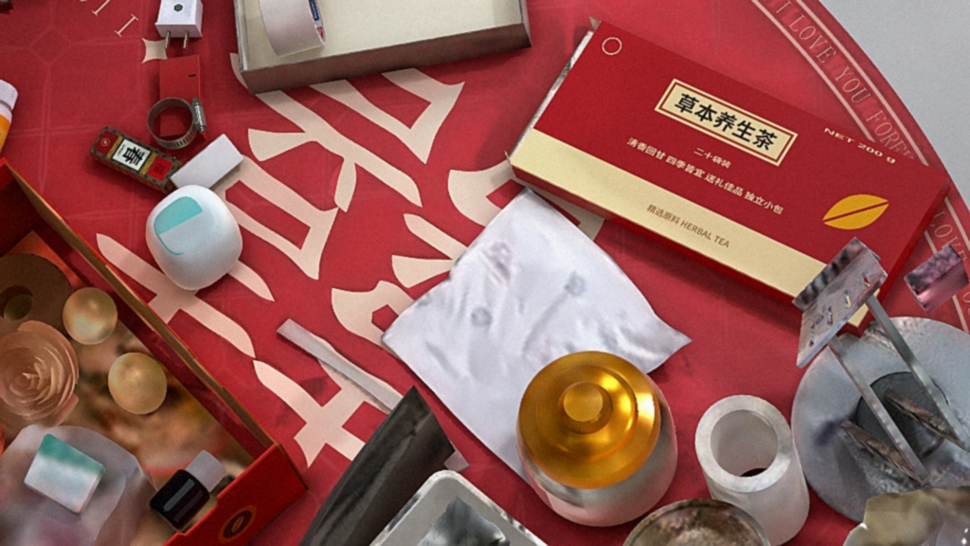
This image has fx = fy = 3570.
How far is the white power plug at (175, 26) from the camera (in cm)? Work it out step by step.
Real size ~ 3.3 cm
Edges: (155, 26), (200, 26)
Size in pixels = 200 - 155 = 45 px
Depth = focal length * real size / size in pixels = 3570 * 3.3 / 45 = 261.8 cm
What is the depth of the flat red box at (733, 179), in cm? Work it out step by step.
Real size ~ 28.7 cm
Edges: (546, 95), (908, 257)
Size in pixels = sqrt((908 - 546)**2 + (257 - 95)**2) = 397 px
Depth = focal length * real size / size in pixels = 3570 * 28.7 / 397 = 258.1 cm
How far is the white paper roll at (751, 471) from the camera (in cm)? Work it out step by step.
Real size ~ 6.3 cm
Edges: (707, 486), (798, 456)
Size in pixels = sqrt((798 - 707)**2 + (486 - 456)**2) = 96 px
Depth = focal length * real size / size in pixels = 3570 * 6.3 / 96 = 234.3 cm
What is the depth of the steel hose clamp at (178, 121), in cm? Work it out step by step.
Real size ~ 4.2 cm
Edges: (148, 128), (204, 116)
Size in pixels = sqrt((204 - 148)**2 + (128 - 116)**2) = 57 px
Depth = focal length * real size / size in pixels = 3570 * 4.2 / 57 = 263.1 cm
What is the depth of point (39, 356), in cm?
250.4
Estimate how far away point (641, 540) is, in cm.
234.3
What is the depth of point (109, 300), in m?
2.522
